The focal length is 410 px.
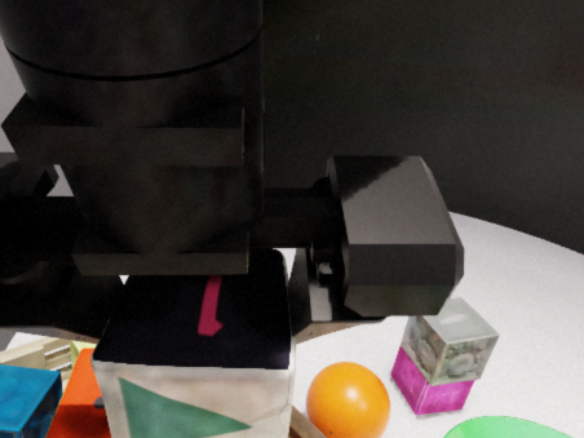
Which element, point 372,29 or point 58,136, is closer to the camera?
point 58,136

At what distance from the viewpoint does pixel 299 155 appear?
1421 millimetres

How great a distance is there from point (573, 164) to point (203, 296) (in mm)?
1010

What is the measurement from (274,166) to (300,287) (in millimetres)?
1357

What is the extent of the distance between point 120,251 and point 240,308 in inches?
3.02

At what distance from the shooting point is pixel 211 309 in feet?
0.586

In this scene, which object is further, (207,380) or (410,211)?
(207,380)

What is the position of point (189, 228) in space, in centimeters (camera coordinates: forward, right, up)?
(10.9, -2.7, -0.2)

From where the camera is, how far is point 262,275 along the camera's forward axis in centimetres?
19.9

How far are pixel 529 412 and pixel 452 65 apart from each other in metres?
0.864

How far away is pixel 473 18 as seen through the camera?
3.248 ft

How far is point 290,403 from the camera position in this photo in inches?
6.69

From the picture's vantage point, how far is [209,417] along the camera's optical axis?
169 mm

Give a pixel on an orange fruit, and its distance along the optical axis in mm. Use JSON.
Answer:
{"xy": [344, 410], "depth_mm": 322}

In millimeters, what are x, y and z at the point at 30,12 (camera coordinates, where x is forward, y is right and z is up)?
(70, -44, 35)

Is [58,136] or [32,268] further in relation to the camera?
[32,268]

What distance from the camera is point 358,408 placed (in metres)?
0.321

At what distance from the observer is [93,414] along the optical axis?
258 millimetres
